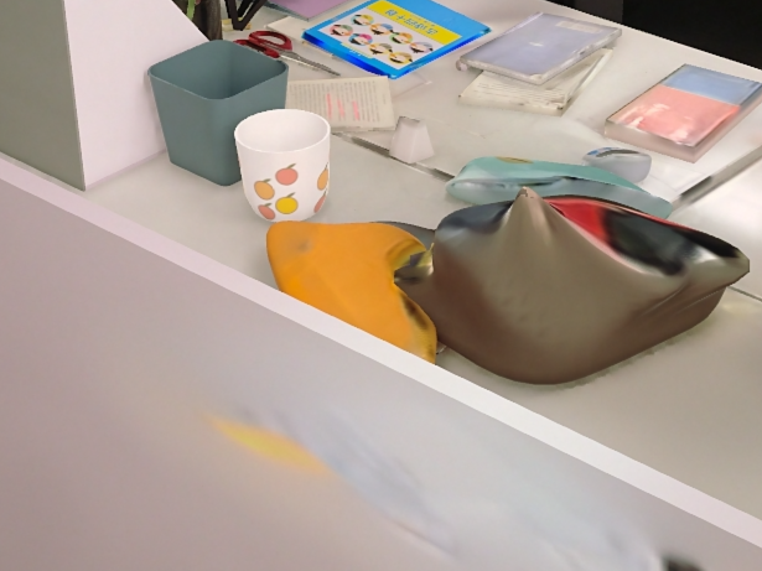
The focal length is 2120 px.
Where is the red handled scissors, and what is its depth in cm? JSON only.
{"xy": [265, 48], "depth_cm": 298.9}
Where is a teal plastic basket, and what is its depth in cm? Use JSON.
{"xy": [214, 78], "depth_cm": 274.1}
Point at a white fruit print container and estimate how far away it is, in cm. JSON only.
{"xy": [270, 160], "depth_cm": 250.8}
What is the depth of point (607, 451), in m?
1.839
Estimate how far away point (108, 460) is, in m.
2.380
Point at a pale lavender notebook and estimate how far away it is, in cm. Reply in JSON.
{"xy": [559, 48], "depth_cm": 293.0}
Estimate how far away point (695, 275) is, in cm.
225.8
